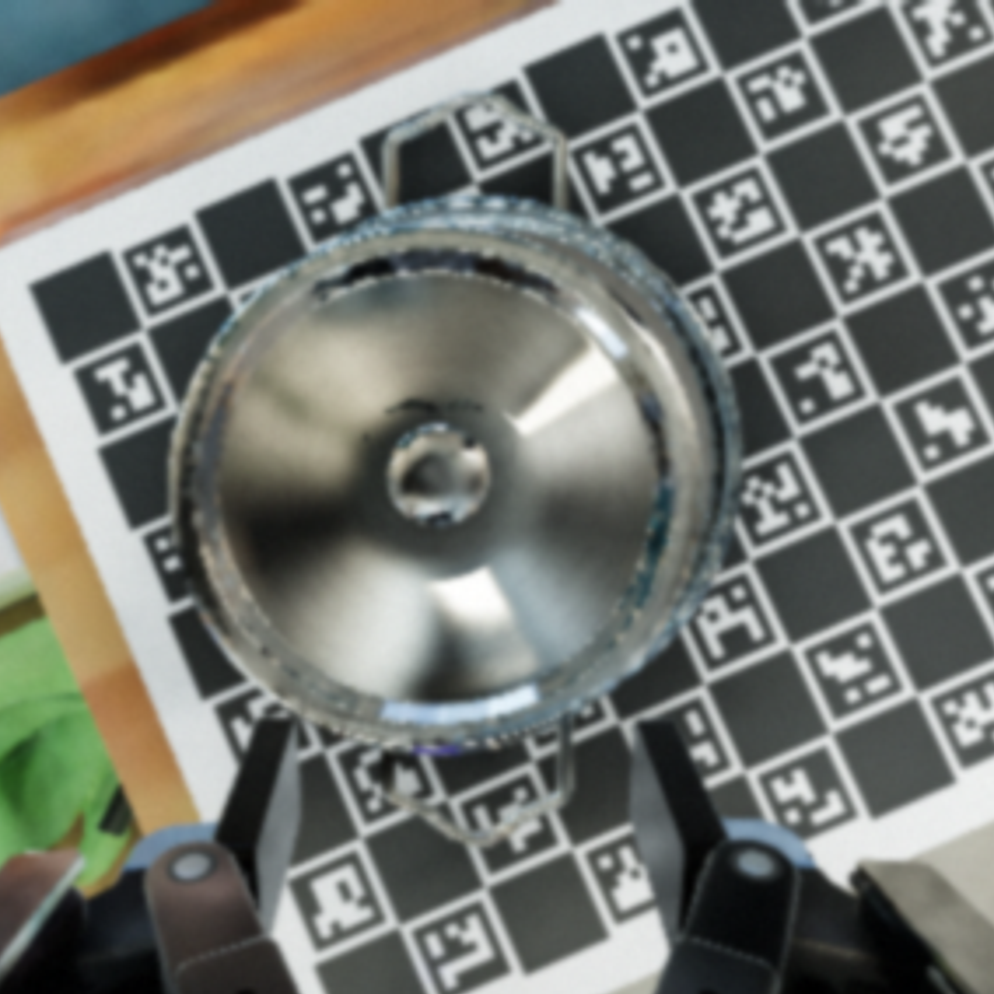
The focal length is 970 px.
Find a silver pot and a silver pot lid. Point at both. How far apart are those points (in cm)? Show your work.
Silver pot: pixel (659, 299), depth ≈ 18.4 cm
Silver pot lid: pixel (512, 540), depth ≈ 17.6 cm
Difference in the image plane ≈ 5.4 cm
Depth difference = 18.4 − 17.6 = 0.8 cm
Total distance = √(difference in the image plane² + depth difference²) = √(5.4² + 0.8²) = 5.5 cm
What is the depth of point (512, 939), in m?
0.203
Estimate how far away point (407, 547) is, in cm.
17.6
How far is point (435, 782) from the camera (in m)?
0.206
